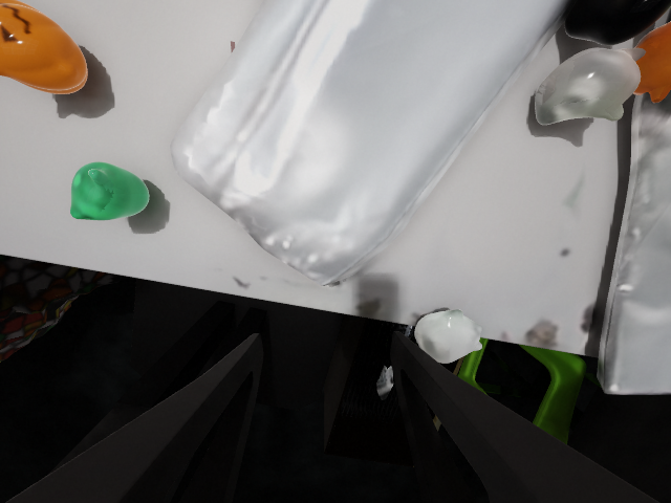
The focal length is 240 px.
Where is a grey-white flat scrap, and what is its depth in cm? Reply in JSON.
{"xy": [385, 383], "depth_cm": 56.5}
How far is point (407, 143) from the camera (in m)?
0.129
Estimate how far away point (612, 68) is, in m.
0.117
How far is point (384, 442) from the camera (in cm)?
66.4
